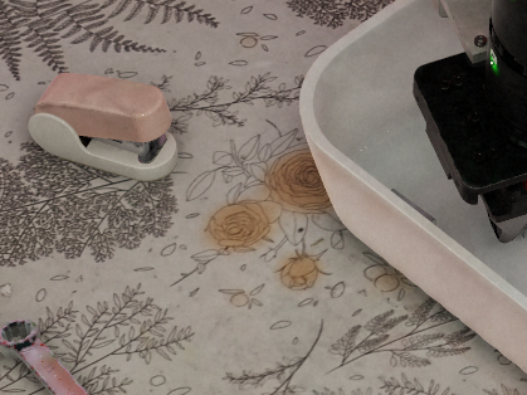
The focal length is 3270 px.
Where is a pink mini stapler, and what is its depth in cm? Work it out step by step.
Location: (137, 111)
Edges: (37, 102), (175, 141)
Apparent size = √((175 - 37)² + (141 - 102)²) = 143 px
Physical size ≈ 6.4 cm
Depth = focal length · physical size / apparent size = 3270 · 6.4 / 143 = 146.3 cm
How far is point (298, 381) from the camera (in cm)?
139.9
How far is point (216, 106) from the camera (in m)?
1.508
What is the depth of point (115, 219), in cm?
146.3
